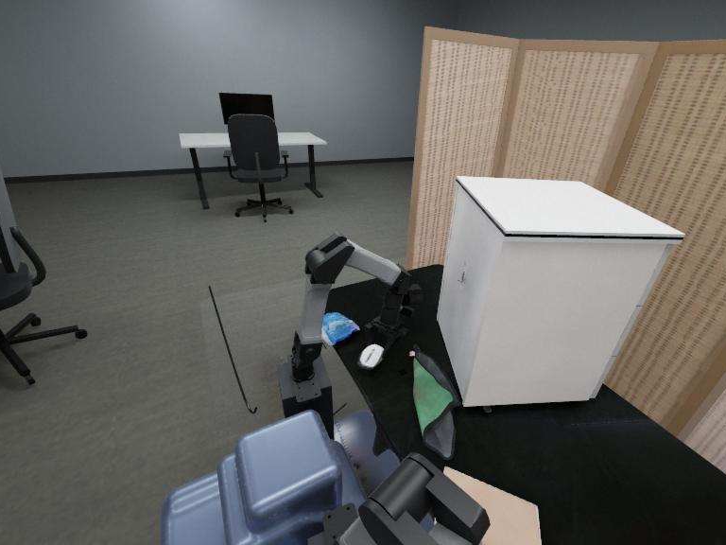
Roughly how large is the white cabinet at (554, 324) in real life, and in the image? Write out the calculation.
Real span ≈ 63.2 cm
Opposite edges: (543, 403), (574, 181)
Apparent span = √((574 − 543)² + (403 − 181)²) = 224 px
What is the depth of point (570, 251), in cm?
71.6
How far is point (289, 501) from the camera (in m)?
0.724
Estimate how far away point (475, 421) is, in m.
0.941
